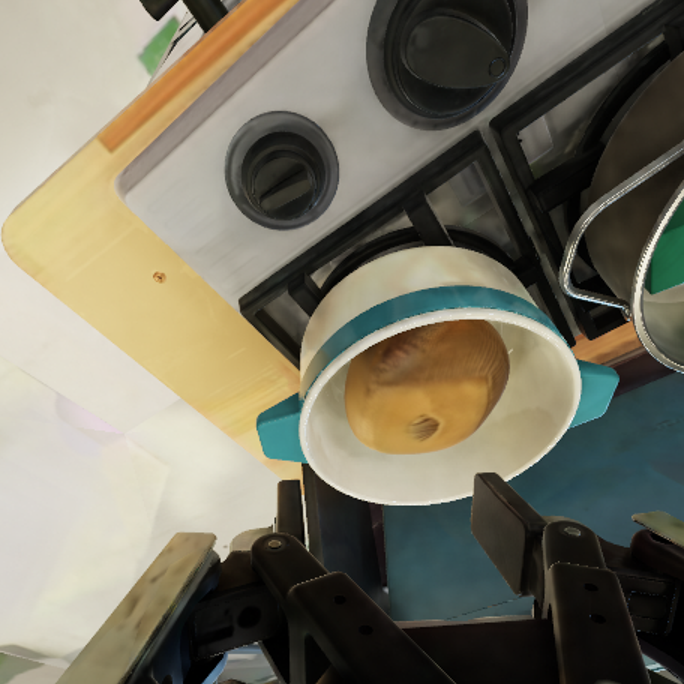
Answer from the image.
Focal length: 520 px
From the end effector fingertips to the spot at pixel [548, 204] it is 15 cm.
The distance between the lens and the stove knob located at [297, 185] is 21 cm.
The gripper, to aim squarely at the stove knob located at [297, 185], must move in the image up.
